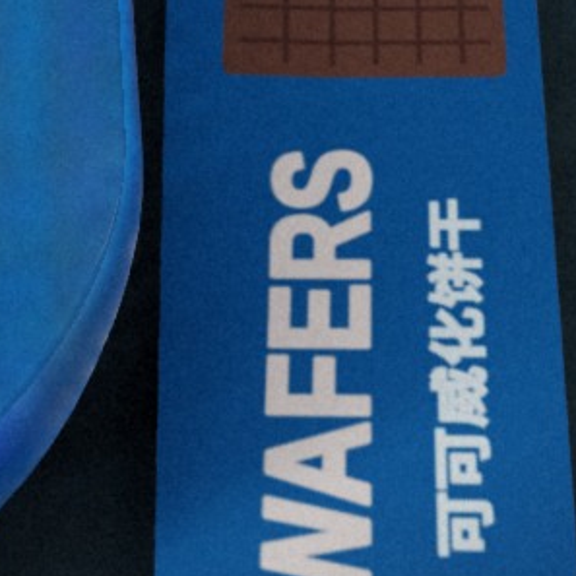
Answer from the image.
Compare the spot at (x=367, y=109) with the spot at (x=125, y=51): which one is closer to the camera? the spot at (x=125, y=51)
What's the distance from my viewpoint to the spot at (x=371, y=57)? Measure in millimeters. about 166 millimetres
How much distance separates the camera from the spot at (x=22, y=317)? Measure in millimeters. about 96 millimetres
